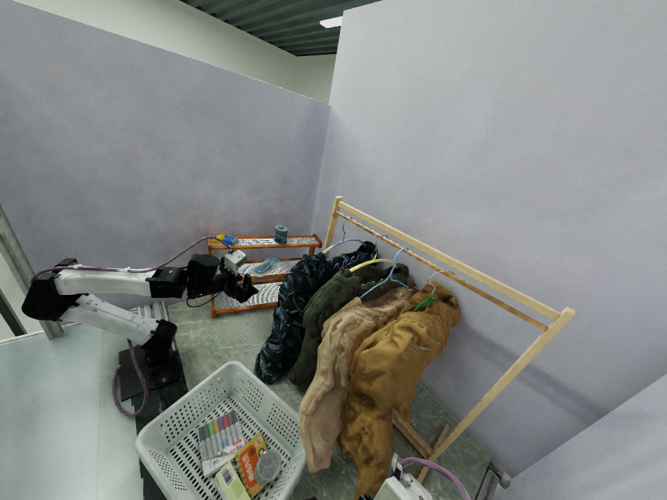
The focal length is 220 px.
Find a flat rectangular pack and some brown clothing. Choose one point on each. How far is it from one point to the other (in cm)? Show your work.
Flat rectangular pack: at (219, 452), depth ≈ 56.9 cm
Brown clothing: at (367, 407), depth ≈ 51.1 cm
Difference in the image plane ≈ 40.0 cm
Depth difference = 56.9 - 51.1 = 5.8 cm
Distance = sqrt(difference in the image plane^2 + depth difference^2) = sqrt(40.0^2 + 5.8^2) = 40.4 cm
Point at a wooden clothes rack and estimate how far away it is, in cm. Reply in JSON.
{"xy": [528, 354], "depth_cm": 43.5}
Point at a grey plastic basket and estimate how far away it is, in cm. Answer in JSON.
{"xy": [145, 439], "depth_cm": 50.4}
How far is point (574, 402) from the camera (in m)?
0.551
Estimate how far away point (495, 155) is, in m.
0.596
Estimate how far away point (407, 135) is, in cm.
77.8
